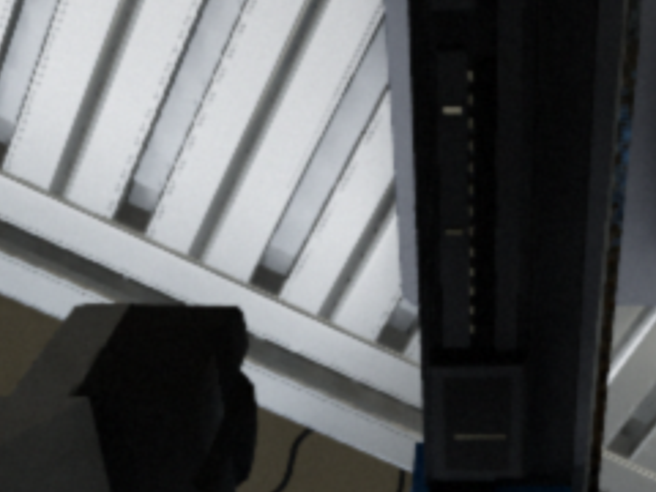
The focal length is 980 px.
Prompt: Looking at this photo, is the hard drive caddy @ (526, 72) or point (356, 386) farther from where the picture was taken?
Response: point (356, 386)

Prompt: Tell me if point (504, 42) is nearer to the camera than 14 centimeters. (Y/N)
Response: Y

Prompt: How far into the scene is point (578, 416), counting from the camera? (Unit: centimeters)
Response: 9.9 centimeters

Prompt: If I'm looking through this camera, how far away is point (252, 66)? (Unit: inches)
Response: 10.1 inches

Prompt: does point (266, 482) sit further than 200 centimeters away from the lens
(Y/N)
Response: N

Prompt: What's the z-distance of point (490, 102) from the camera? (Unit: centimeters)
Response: 8.2 centimeters

